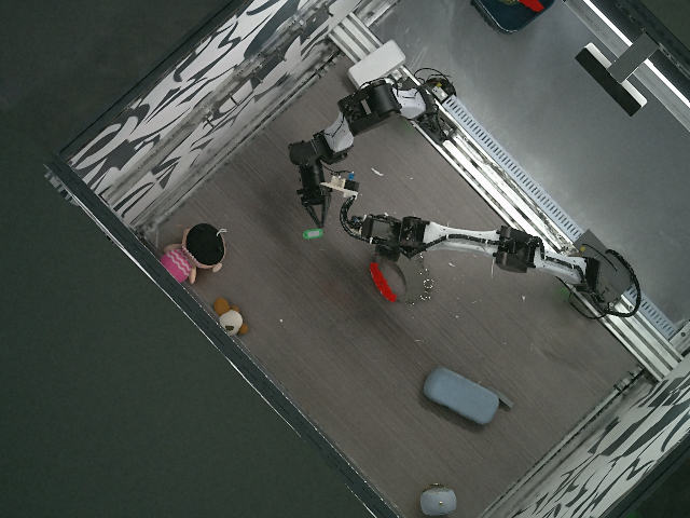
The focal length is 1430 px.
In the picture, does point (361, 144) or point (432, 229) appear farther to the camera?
point (361, 144)

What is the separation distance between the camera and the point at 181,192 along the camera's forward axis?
3.756 m

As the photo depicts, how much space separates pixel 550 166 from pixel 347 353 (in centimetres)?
71.8

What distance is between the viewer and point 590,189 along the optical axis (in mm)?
3725

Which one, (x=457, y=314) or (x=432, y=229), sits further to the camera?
(x=457, y=314)

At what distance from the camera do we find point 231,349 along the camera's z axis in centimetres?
270.5

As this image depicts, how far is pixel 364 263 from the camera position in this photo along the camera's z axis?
3699 mm

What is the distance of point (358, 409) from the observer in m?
3.657

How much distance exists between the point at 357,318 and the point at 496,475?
0.533 m

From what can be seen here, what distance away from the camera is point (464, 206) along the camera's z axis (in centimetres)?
371.7

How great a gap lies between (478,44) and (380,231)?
2.143 feet

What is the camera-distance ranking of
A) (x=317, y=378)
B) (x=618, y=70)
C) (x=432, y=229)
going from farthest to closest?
(x=317, y=378)
(x=432, y=229)
(x=618, y=70)

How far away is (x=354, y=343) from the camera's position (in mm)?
3676

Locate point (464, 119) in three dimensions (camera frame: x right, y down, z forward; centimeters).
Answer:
(31.1, -36.5, 374.2)

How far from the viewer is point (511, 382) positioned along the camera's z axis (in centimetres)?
367.0

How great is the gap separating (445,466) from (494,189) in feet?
2.381

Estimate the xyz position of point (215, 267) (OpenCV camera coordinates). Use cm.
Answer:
(-33.0, 2.1, 364.1)
